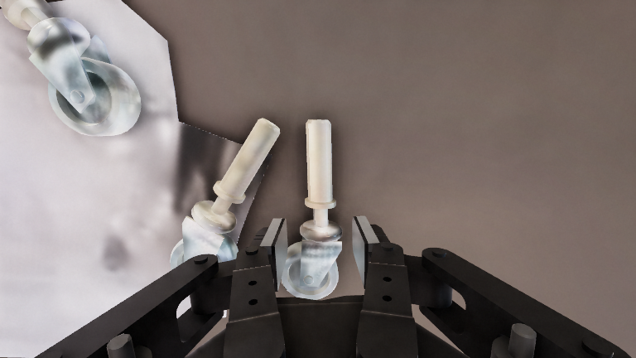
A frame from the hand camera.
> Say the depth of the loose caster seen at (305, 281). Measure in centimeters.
17.2 cm
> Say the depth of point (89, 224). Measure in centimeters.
18.0 cm
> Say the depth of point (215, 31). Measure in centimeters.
15.4 cm
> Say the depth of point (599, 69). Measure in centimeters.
15.3 cm
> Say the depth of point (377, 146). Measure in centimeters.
16.9 cm
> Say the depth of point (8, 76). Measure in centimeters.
15.8 cm
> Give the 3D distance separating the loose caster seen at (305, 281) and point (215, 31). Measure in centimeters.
15.4 cm
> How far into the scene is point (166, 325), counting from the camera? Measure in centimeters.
8.4 cm
